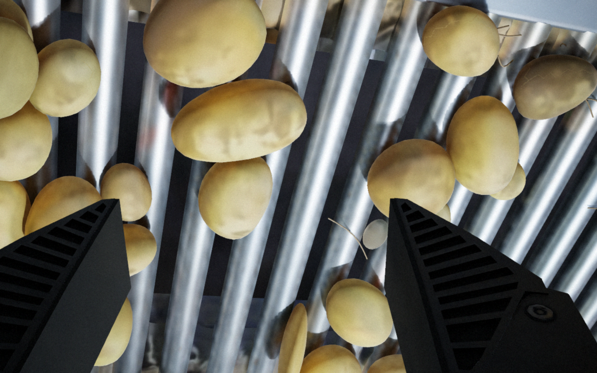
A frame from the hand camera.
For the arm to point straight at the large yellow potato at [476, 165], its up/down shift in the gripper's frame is 0.048 m down.
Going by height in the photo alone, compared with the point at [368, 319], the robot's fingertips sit higher.
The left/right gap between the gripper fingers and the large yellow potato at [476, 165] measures 0.107 m to the right.
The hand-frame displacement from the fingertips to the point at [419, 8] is 0.072 m to the right, 0.033 m up and 0.170 m forward.
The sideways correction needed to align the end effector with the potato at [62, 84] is 0.094 m to the left.
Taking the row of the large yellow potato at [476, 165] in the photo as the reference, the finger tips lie below it.
